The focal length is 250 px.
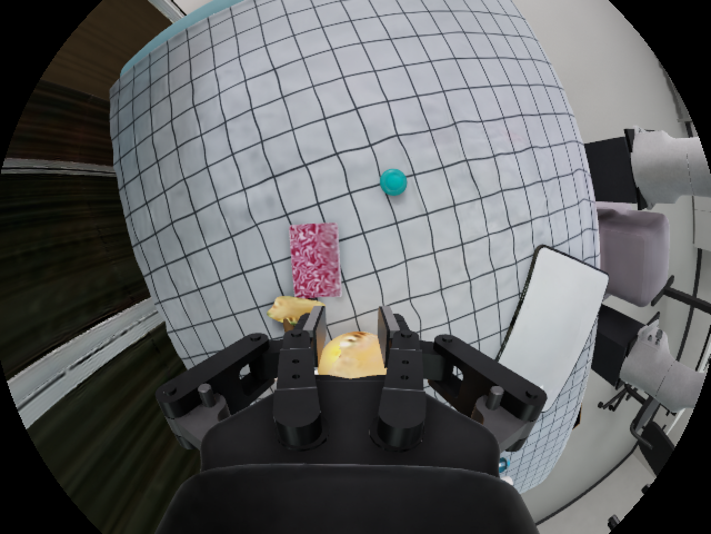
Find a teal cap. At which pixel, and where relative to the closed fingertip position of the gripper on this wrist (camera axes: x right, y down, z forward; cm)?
(398, 183), offset (4.9, -12.6, 11.2)

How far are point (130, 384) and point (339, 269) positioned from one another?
397mm

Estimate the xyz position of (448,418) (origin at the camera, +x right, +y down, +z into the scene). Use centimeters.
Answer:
(2.7, 4.4, 6.0)

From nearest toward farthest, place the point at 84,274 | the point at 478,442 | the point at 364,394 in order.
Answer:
the point at 478,442, the point at 364,394, the point at 84,274

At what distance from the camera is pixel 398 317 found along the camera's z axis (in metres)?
0.14

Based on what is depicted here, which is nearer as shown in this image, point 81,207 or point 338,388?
point 338,388

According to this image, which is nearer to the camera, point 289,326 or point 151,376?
point 289,326

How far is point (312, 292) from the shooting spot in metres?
0.29

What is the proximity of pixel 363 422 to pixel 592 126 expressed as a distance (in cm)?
172.3

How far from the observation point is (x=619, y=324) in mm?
428

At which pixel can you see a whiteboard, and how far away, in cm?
[558, 296], 30.1 cm

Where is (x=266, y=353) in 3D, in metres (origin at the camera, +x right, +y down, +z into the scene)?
(-0.039, 0.038, 0.103)

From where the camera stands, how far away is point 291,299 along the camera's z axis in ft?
0.93

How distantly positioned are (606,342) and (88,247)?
4.136 ft

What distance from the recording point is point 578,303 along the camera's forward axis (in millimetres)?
305

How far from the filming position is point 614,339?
397 millimetres

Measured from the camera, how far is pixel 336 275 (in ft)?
0.95

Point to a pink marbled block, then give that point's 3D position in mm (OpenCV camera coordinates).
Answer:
(313, 267), at (-48, 1, 289)

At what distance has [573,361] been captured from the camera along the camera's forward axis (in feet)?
1.09

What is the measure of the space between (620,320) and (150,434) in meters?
1.14
